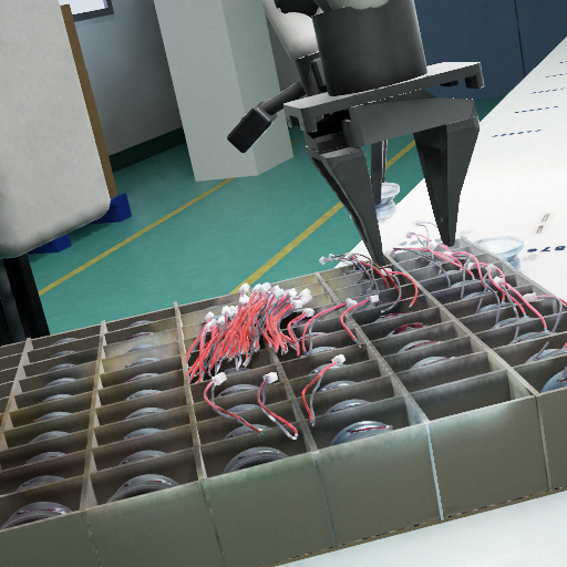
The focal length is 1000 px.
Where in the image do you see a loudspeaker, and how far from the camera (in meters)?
(497,279), 0.691 meters

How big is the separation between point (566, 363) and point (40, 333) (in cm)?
73.7

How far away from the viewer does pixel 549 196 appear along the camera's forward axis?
1130mm

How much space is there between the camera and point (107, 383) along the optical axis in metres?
0.694

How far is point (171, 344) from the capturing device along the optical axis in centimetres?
72.6

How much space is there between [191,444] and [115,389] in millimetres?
104

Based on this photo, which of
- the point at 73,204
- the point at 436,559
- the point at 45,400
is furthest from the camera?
the point at 73,204

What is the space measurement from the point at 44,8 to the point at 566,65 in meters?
1.400

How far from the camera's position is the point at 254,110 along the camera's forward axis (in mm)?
912

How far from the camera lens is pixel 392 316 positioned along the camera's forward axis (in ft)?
2.254

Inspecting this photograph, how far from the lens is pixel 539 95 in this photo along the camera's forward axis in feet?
5.956

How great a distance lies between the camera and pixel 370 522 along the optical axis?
1.736 ft

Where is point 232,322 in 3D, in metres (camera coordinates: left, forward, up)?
(0.037, 0.726, -0.029)

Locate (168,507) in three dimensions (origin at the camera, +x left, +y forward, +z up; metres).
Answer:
(0.058, 0.509, -0.114)

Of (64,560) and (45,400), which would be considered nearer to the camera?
(64,560)

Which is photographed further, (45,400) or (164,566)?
(45,400)

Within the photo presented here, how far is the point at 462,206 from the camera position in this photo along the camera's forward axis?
3.829 feet

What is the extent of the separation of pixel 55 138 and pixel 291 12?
0.286 meters
